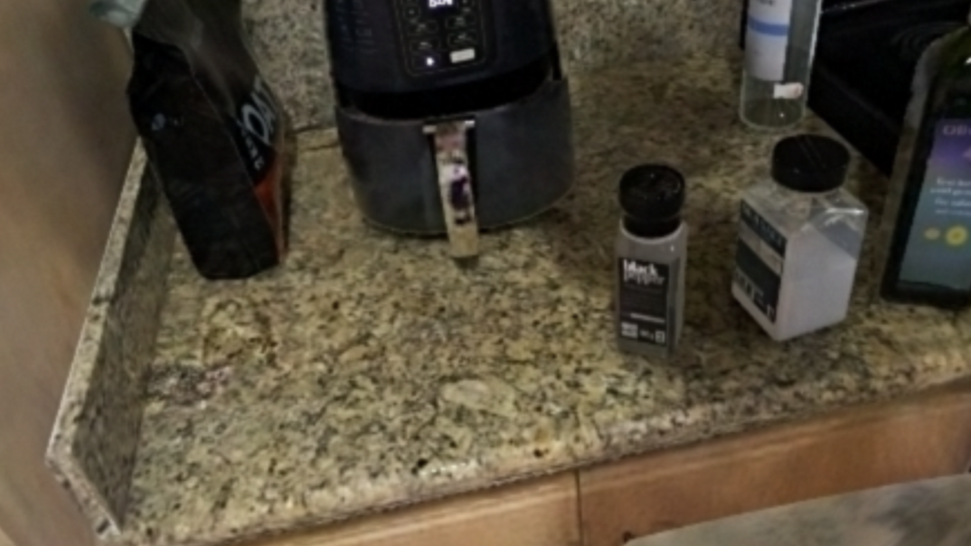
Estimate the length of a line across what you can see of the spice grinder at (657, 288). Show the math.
Real span ≈ 5.8 cm
Edge pixels: (615, 286), (684, 290)
Span in pixels = sqrt((684 - 615)^2 + (290 - 286)^2) = 69 px
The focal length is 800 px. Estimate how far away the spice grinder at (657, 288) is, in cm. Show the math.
Distance from the camera = focal length * real span / span in pixels = 800 * 5.8 / 69 = 67.2 cm
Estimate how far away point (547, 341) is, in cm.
74.9
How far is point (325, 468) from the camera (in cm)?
67.4
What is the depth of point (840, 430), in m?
0.755
